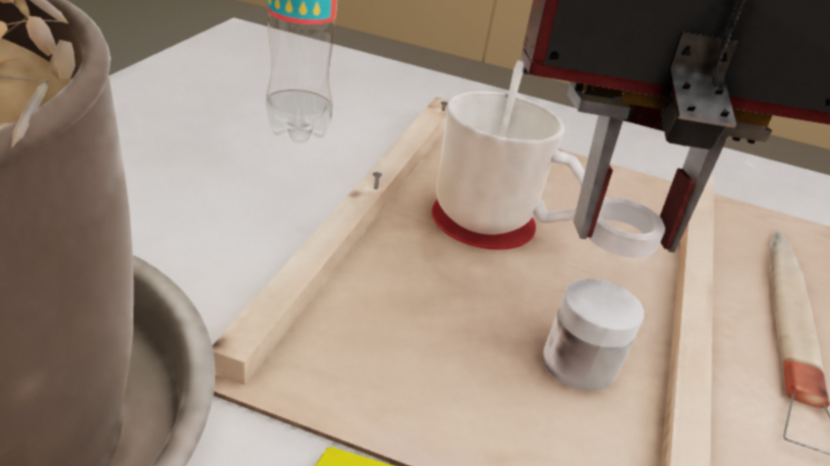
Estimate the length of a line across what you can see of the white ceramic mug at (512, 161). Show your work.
Actual span ≈ 11.2 cm
Endpoints: (503, 232), (521, 97)
Span in the image = √((521 − 503)² + (232 − 97)²) = 136 px
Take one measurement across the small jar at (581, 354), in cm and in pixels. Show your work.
Actual span ≈ 4.8 cm
Endpoints: (547, 340), (619, 370)
Span in the image = √((619 − 547)² + (370 − 340)²) = 78 px
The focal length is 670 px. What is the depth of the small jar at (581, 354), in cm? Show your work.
Depth = focal length × actual span ÷ span in the image = 670 × 4.8 ÷ 78 = 41.2 cm
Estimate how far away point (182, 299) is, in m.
0.378
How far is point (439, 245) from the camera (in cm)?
52.3
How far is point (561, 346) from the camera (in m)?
0.413
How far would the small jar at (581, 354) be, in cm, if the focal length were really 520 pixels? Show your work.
Depth = focal length × actual span ÷ span in the image = 520 × 4.8 ÷ 78 = 32.0 cm
